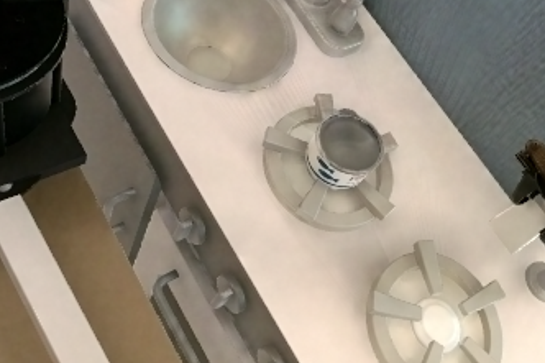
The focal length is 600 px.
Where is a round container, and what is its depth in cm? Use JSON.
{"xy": [347, 140], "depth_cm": 53.9}
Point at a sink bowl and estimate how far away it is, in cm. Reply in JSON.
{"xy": [215, 50], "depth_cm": 68.1}
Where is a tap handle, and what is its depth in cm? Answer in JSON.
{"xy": [345, 12], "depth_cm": 64.1}
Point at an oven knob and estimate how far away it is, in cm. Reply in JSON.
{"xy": [224, 296], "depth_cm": 51.7}
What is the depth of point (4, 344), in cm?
32.8
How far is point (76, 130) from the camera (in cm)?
73.8
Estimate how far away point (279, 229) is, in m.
0.53
